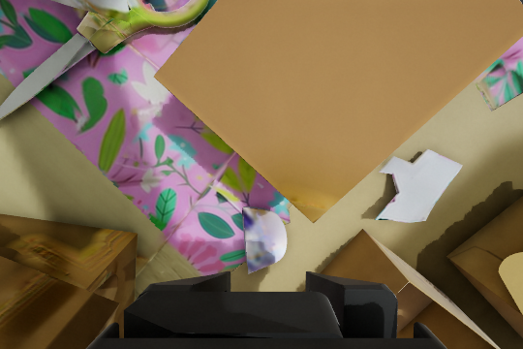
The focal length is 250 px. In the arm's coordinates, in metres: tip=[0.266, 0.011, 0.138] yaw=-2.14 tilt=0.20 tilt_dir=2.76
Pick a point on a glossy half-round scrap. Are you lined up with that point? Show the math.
Glossy half-round scrap: pixel (258, 239)
Where the gripper would land: (266, 244)
Gap right in the picture ≈ -0.008 m
Gap up in the picture ≈ 0.005 m
Picture right, in the arm's axes = (cos(yaw), sin(yaw)) = (cos(-2.14), sin(-2.14)) = (-0.539, -0.842)
Picture up, in the arm's axes = (-sin(yaw), cos(yaw)) = (0.842, -0.539)
Move = gap right * picture right + gap up * picture up = -0.008 * (-0.539, -0.842) + 0.005 * (0.842, -0.539) = (0.009, 0.004) m
Goal = tip + move = (0.266, 0.011) + (0.009, 0.004) = (0.275, 0.015) m
Distance to move = sqrt(0.009^2 + 0.004^2) = 0.010 m
Lined up (within 0.02 m)? 0.010 < 0.02, so yes
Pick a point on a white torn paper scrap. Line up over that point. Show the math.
White torn paper scrap: pixel (413, 206)
Where the gripper would land: (266, 244)
Gap right in the picture ≈ 0.115 m
Gap up in the picture ≈ 0.038 m
Picture right, in the arm's axes = (cos(yaw), sin(yaw)) = (cos(-2.14), sin(-2.14)) = (-0.539, -0.842)
Picture up, in the arm's axes = (-sin(yaw), cos(yaw)) = (0.842, -0.539)
Move = gap right * picture right + gap up * picture up = 0.115 * (-0.539, -0.842) + 0.038 * (0.842, -0.539) = (-0.030, -0.117) m
Goal = tip + move = (0.266, 0.011) + (-0.030, -0.117) = (0.236, -0.106) m
Distance to move = sqrt((-0.030)^2 + (-0.117)^2) = 0.121 m
Lined up before the move (within 0.02 m)? 0.121 >= 0.02, so no
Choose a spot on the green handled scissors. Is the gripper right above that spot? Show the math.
Green handled scissors: pixel (95, 23)
Where the gripper would land: (266, 244)
Gap right in the picture ≈ -0.112 m
Gap up in the picture ≈ 0.167 m
Picture right, in the arm's axes = (cos(yaw), sin(yaw)) = (cos(-2.14), sin(-2.14)) = (-0.539, -0.842)
Picture up, in the arm's axes = (-sin(yaw), cos(yaw)) = (0.842, -0.539)
Move = gap right * picture right + gap up * picture up = -0.112 * (-0.539, -0.842) + 0.167 * (0.842, -0.539) = (0.201, 0.004) m
Goal = tip + move = (0.266, 0.011) + (0.201, 0.004) = (0.467, 0.015) m
Distance to move = sqrt(0.201^2 + 0.004^2) = 0.201 m
Lined up (within 0.02 m)? 0.201 >= 0.02, so no
